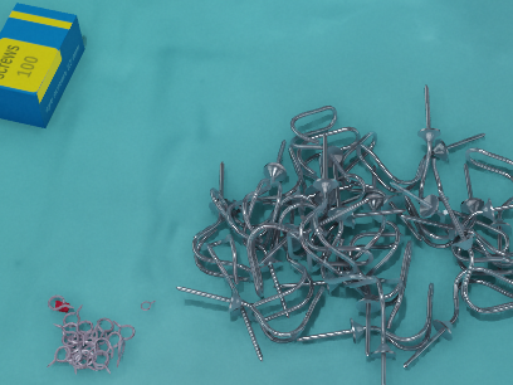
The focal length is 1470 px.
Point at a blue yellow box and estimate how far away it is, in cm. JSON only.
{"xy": [50, 47], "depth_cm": 81.0}
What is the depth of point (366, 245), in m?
0.738
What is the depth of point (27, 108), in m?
0.801
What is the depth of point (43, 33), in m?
0.816
